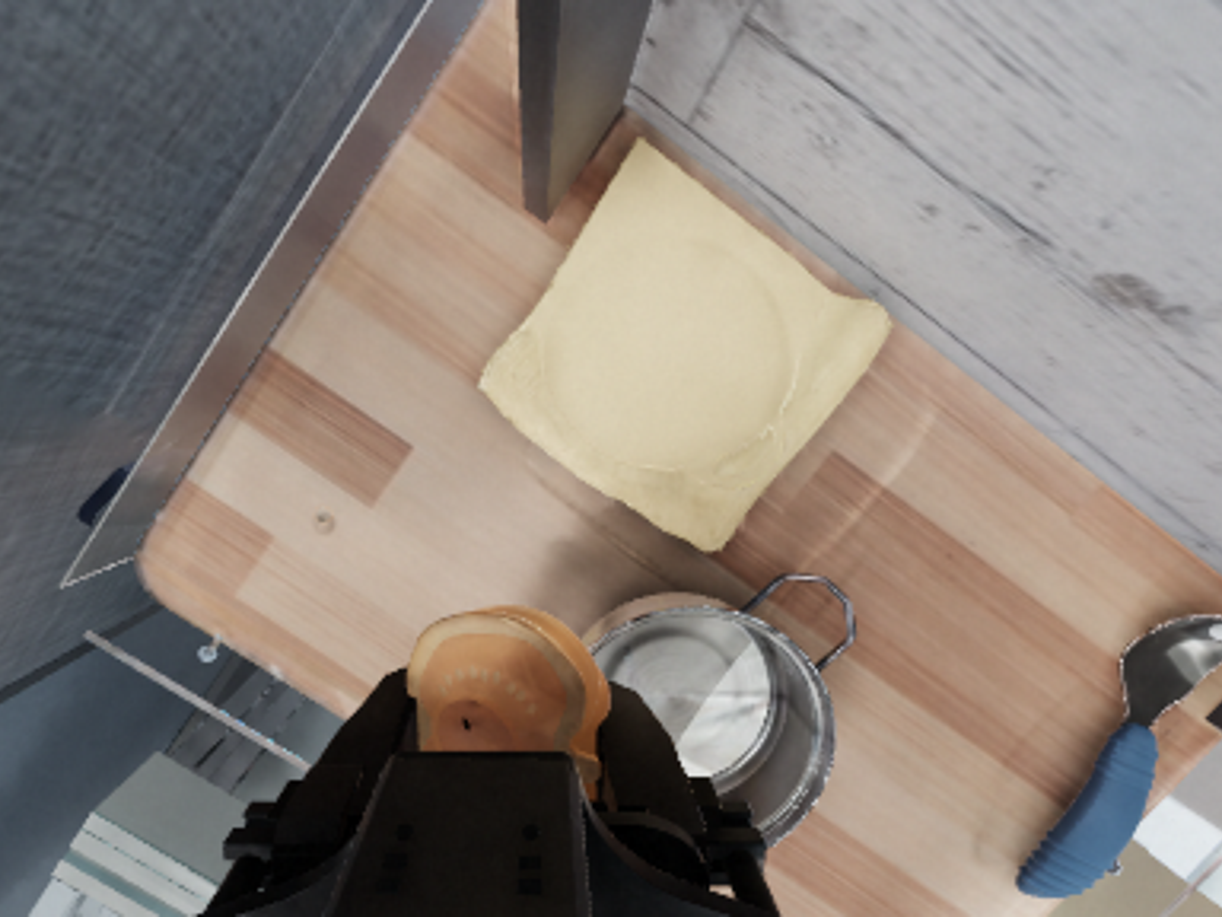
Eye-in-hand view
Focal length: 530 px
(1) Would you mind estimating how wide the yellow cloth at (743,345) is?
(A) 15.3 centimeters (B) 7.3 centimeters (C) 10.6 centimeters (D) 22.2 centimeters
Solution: C
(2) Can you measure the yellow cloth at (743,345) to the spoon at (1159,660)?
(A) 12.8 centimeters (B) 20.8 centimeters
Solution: B
